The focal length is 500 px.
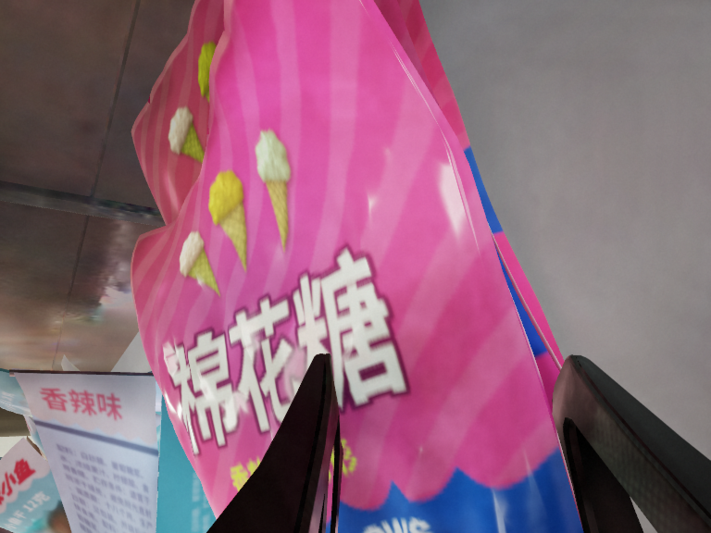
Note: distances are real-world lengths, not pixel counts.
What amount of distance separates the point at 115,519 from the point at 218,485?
0.116 meters

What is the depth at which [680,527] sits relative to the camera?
0.066 metres

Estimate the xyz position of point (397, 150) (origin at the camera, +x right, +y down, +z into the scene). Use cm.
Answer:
(0.7, -2.0, 8.6)

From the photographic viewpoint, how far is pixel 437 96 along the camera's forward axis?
17.1cm

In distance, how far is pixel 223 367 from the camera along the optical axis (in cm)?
14.6

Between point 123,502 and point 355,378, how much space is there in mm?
181

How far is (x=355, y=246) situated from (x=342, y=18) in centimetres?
4.3

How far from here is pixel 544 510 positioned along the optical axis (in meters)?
0.092

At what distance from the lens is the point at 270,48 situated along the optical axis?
0.097 meters

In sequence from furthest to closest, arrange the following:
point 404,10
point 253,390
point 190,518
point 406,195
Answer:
point 190,518 → point 404,10 → point 253,390 → point 406,195

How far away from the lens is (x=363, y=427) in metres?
0.109

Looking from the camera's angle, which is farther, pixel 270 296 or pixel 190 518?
pixel 190 518

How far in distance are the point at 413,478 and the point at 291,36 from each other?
0.293 ft

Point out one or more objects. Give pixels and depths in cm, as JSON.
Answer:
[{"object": "packet", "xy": [99, 413], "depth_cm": 23.9}]

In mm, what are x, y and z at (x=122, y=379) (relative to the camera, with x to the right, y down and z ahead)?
(-117, 57, 251)

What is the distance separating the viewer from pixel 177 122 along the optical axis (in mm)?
176

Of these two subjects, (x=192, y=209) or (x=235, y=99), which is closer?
(x=235, y=99)

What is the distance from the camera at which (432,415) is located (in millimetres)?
99
